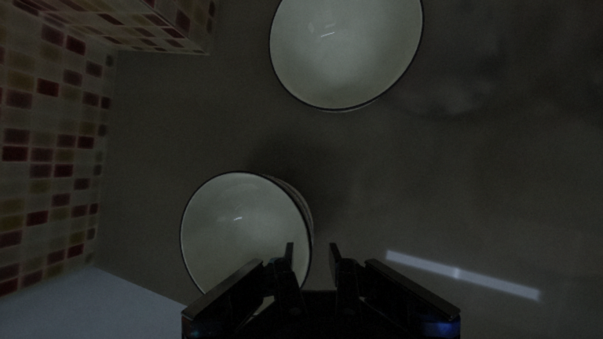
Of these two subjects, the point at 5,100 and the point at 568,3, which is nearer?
the point at 568,3

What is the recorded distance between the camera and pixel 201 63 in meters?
0.327

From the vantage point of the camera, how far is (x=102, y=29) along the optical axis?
298 millimetres

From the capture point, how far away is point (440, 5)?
0.243 m

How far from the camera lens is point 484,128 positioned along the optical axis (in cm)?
23.6

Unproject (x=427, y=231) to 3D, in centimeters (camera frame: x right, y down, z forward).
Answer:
(16.1, 7.9, 25.3)

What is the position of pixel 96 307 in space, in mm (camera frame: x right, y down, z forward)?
(-437, 293, 421)

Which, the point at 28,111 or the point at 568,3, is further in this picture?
the point at 28,111

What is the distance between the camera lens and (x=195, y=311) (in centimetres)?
9.5

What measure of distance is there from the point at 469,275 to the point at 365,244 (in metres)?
0.126

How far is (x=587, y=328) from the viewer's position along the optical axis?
0.218 metres

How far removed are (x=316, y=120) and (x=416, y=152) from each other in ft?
0.456

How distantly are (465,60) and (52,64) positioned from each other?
0.575 m

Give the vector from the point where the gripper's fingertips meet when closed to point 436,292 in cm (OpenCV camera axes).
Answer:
(16.2, 7.6, 5.9)

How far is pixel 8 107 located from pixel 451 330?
0.521 meters

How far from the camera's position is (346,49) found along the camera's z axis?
0.266 meters

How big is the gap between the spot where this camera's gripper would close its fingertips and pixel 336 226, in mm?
96

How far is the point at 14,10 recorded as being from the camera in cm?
25.7

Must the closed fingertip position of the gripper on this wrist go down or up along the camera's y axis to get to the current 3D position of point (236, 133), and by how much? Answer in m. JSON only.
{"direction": "up", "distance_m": 0.139}

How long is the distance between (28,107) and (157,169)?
17.5 centimetres

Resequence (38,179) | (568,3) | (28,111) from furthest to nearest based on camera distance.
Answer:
(38,179) > (28,111) > (568,3)

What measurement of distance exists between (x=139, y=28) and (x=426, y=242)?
48.4 centimetres

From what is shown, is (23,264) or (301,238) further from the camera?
(23,264)

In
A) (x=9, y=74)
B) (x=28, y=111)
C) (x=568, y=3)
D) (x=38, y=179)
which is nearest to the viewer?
(x=568, y=3)

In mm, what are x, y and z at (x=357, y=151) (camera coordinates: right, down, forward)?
(77, -25, 271)

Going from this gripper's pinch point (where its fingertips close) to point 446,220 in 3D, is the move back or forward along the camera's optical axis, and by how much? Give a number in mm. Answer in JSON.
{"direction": "forward", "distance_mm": 54}

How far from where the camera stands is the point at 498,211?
0.235 metres
